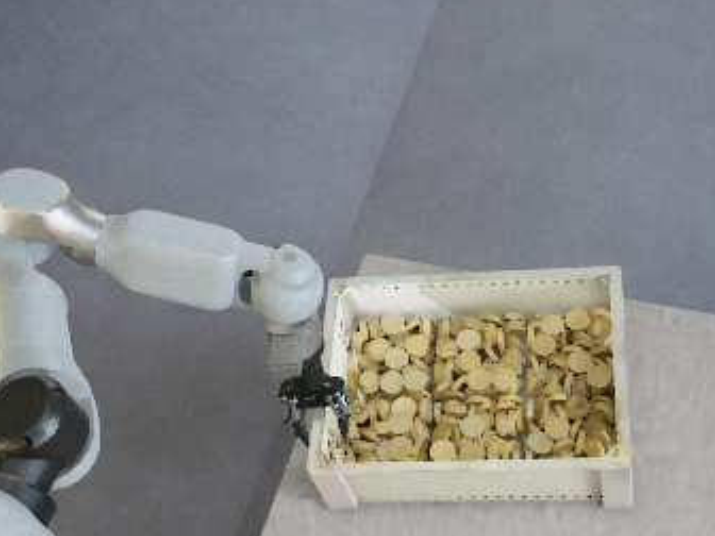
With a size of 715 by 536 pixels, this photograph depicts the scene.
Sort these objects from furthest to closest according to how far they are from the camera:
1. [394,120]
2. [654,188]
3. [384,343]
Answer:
[394,120] > [654,188] > [384,343]

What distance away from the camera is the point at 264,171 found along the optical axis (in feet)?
10.76

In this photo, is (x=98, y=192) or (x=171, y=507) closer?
(x=171, y=507)

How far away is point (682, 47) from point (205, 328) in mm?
1450

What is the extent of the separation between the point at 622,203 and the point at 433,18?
84.3 cm

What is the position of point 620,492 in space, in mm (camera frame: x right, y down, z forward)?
(369, 315, 1733)

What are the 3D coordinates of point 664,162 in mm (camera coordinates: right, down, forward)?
(767, -263, 3049)

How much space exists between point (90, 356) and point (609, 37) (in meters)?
1.59

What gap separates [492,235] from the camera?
3021 millimetres

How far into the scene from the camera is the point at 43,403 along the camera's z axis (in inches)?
54.24

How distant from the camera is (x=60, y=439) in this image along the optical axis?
1382 millimetres

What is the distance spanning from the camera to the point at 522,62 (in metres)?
3.32

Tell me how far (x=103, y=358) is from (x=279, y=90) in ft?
2.96

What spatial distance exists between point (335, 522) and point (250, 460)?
976mm

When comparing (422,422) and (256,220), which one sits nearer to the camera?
(422,422)

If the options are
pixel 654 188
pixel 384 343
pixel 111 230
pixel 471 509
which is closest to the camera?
pixel 111 230

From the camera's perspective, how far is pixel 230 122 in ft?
11.16

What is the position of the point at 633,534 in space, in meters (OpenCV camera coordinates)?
(0.391, 0.379, 1.750)

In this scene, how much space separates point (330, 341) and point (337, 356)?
0.107 ft

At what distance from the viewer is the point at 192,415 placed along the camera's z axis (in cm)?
290.0

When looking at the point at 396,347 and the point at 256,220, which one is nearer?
the point at 396,347

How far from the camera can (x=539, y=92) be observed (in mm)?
3251

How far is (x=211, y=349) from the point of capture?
2.99 m
